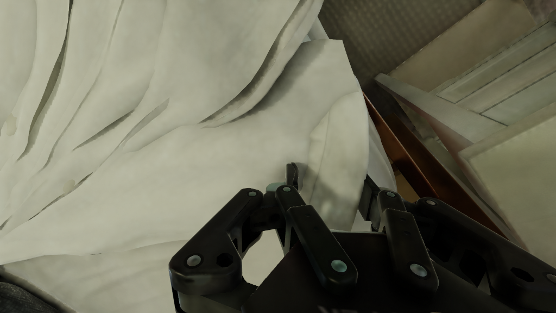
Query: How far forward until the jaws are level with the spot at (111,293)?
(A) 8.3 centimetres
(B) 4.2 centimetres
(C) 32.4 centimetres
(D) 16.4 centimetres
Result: (A)
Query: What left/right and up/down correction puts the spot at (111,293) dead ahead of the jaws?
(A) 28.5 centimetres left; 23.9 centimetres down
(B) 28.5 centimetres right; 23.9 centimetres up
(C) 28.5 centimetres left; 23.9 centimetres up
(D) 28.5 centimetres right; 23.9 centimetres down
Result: (A)
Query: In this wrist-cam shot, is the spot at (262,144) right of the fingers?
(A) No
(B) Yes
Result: (A)
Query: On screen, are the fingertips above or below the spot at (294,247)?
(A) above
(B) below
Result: (A)
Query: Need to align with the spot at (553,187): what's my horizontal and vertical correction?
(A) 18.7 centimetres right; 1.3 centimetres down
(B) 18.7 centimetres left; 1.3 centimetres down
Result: (A)
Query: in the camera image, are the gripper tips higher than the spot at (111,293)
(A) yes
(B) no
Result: (A)
